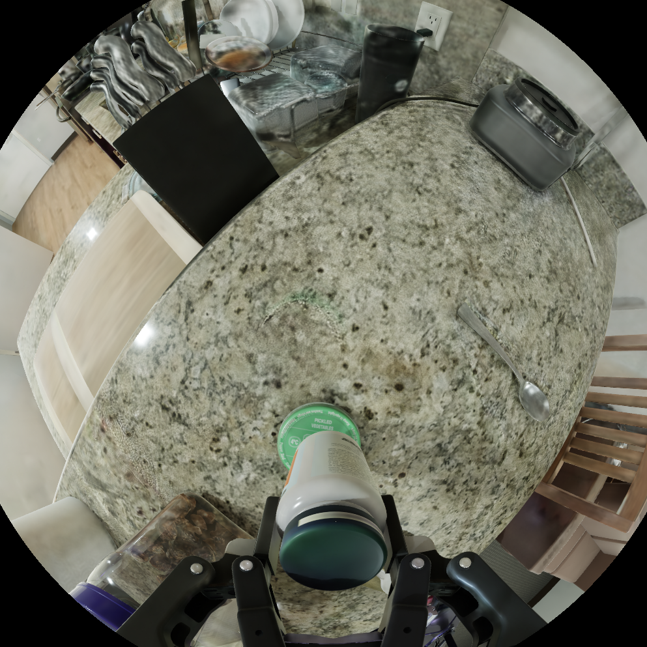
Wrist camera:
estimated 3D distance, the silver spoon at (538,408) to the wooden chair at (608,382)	0.56 m
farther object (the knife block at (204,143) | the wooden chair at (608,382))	the wooden chair
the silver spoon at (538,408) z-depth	0.20 m
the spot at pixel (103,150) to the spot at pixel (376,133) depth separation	0.60 m
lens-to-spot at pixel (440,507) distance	0.20 m
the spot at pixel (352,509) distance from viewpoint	0.08 m
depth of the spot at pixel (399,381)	0.22 m
